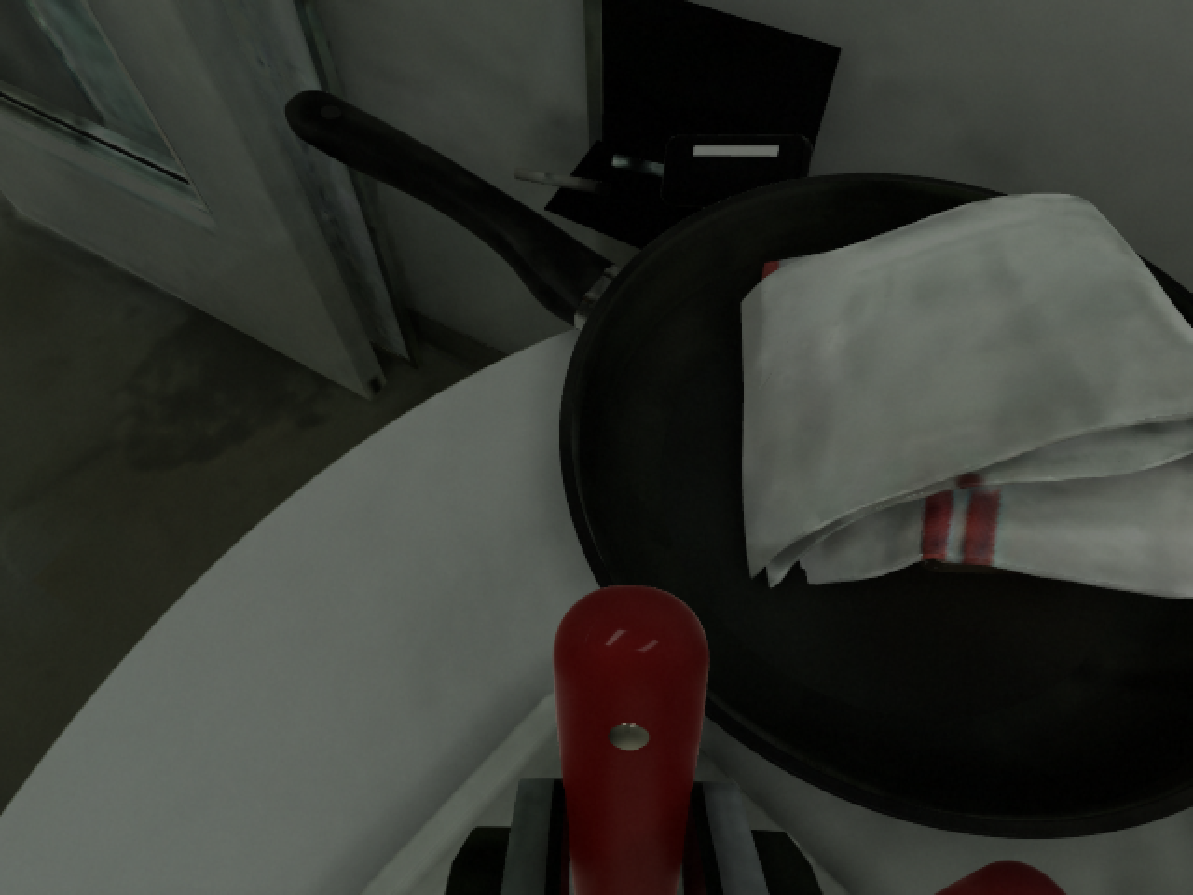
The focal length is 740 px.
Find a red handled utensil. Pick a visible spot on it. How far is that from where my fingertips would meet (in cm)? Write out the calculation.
Where the fingertips would meet: pixel (627, 840), depth ≈ 10.1 cm
Red handled utensil: pixel (616, 702), depth ≈ 8.0 cm
Ahead = object depth − fingertip depth = 8.0 − 10.1 = -2.1 cm
Right of the fingertips ≈ -0.2 cm
Down from the fingertips ≈ -2.6 cm
Total distance = √(ahead² + right² + down²) = √((-2.1)² + (-0.2)² + (-2.6)²) = 3.3 cm
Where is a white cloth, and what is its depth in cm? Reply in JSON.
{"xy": [1018, 336], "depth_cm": 29.1}
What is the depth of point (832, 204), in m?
0.399
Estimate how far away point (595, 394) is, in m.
0.352
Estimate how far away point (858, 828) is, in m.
0.290
